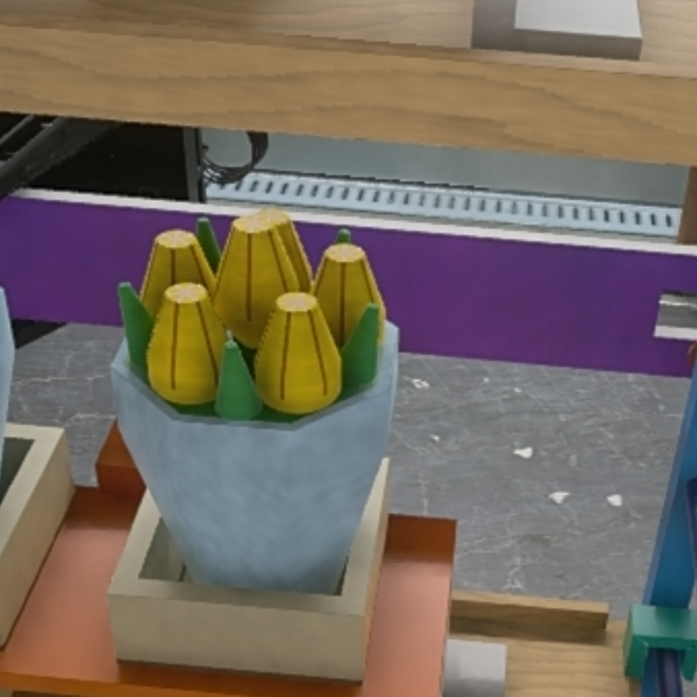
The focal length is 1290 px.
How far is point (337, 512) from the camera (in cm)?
24.4
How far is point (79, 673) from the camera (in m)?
0.259
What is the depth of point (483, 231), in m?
0.305
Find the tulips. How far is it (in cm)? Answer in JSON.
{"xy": [287, 429], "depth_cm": 22.0}
